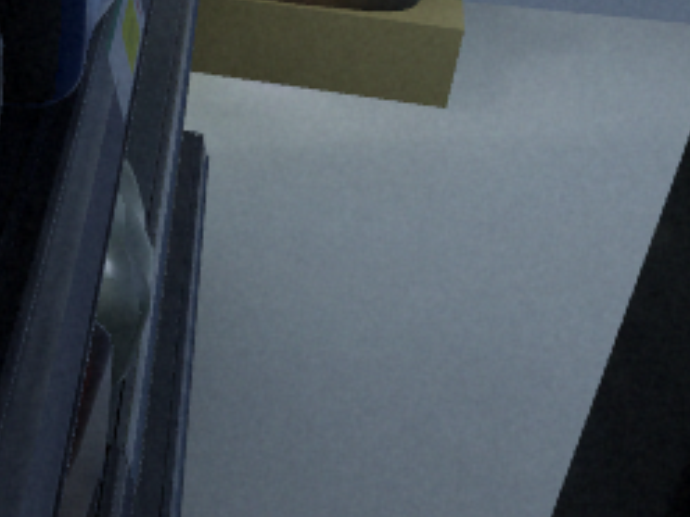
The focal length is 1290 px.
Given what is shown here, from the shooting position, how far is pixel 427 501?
144.9 centimetres

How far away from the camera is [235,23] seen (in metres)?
2.23

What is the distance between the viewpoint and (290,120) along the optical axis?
7.140 feet

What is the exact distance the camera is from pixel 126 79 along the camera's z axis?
17.27 inches

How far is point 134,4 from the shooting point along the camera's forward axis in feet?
1.57

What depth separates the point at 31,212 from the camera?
0.31 metres
